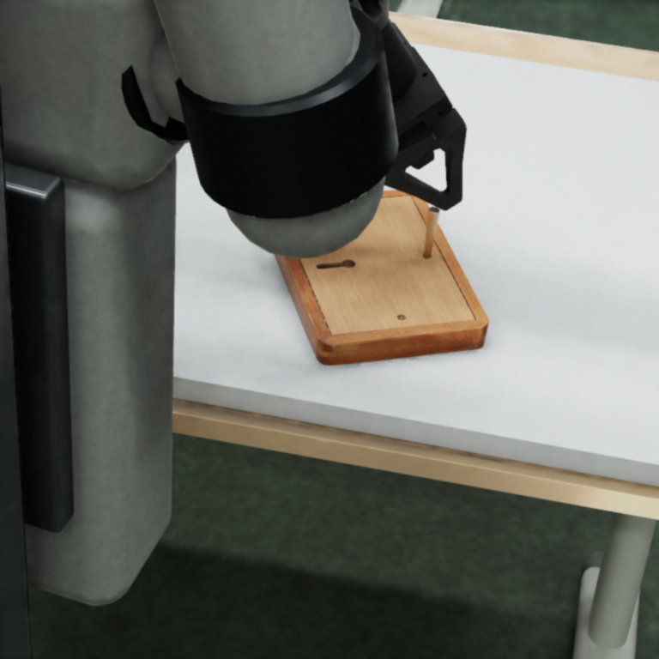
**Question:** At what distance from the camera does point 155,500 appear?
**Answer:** 1.009 metres

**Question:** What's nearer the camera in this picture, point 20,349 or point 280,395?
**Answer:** point 20,349

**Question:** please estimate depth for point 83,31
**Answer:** 0.781 metres

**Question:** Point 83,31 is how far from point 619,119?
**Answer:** 0.763 metres

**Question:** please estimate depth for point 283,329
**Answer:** 1.206 metres

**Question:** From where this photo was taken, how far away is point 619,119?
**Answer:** 1.459 metres

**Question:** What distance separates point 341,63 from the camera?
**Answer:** 0.768 metres

